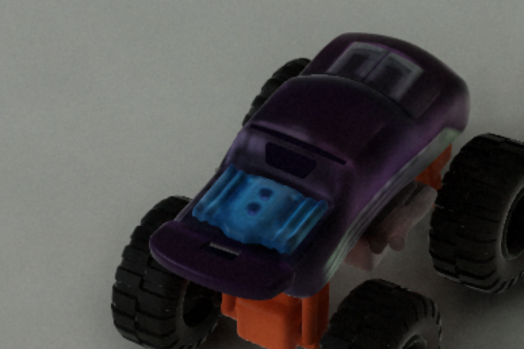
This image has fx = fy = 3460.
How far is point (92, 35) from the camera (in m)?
0.672
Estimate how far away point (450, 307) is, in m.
0.615
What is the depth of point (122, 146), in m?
0.649
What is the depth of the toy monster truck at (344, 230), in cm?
59.9
